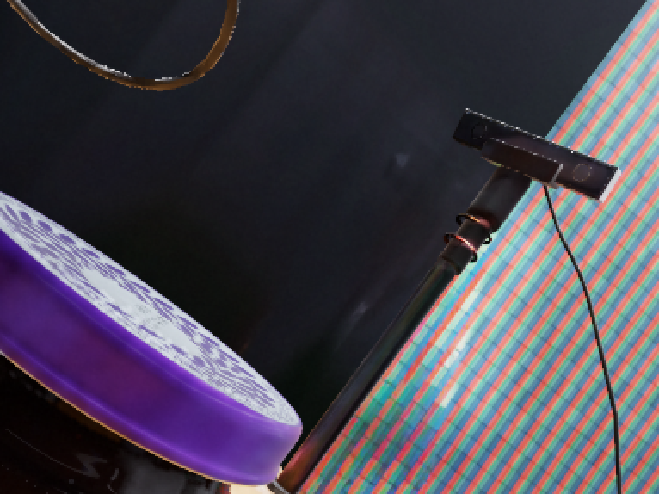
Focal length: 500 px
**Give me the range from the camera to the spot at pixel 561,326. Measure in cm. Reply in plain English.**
106.9 centimetres from the camera.

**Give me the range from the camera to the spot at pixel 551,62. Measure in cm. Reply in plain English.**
99.5 centimetres from the camera.

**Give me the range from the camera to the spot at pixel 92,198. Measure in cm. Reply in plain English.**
68.7 centimetres from the camera.

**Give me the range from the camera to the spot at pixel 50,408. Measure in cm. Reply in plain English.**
5.0 centimetres from the camera.

